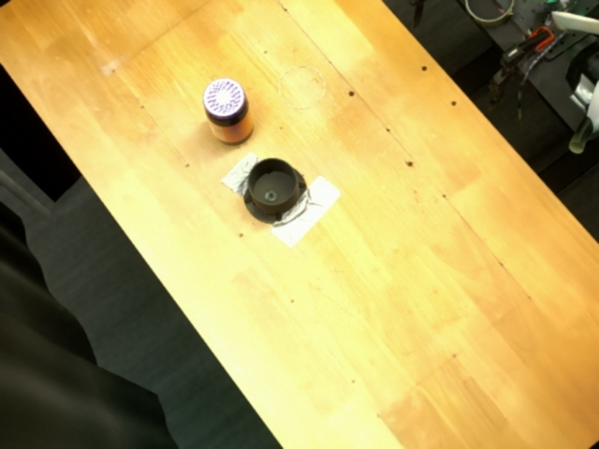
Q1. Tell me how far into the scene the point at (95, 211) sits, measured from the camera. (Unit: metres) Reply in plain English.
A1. From where the picture was taken, the point at (95, 211) is about 2.4 metres away.

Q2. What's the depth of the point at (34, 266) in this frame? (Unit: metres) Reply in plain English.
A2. The estimated depth of the point at (34, 266) from the camera is 2.3 metres.

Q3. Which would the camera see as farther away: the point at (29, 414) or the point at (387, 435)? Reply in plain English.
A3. Of the pair the point at (29, 414) and the point at (387, 435), the one farther out is the point at (387, 435).

